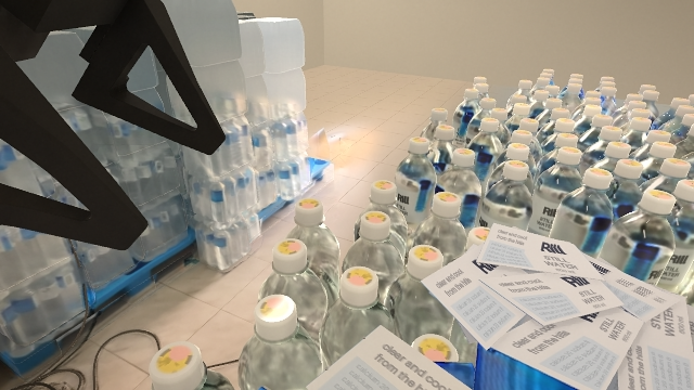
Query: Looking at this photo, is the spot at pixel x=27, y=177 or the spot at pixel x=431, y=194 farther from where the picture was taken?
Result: spot at pixel x=27, y=177
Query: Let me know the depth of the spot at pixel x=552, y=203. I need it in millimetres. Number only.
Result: 536
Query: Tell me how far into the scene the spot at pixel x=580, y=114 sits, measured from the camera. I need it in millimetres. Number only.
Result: 789
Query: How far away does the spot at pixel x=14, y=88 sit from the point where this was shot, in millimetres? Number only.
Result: 102
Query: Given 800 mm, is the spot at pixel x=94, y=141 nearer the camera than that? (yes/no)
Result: no
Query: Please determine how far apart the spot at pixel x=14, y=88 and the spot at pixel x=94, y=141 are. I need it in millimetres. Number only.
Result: 1607
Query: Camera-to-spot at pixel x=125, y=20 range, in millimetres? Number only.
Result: 188
